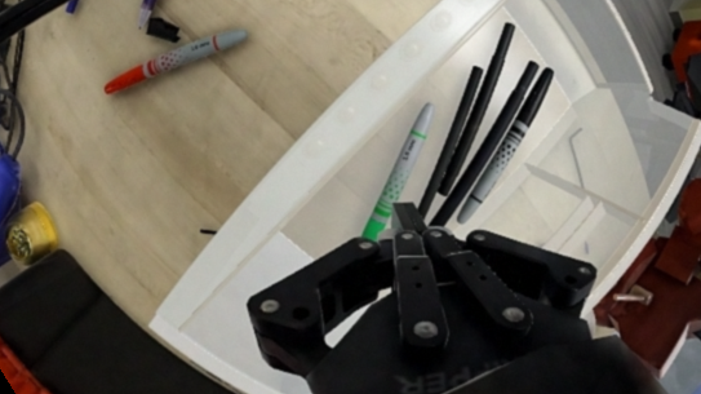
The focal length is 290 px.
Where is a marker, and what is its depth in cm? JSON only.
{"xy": [422, 118], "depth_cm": 18.1}
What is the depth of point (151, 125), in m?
0.184
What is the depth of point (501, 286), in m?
0.075
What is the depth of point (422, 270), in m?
0.086
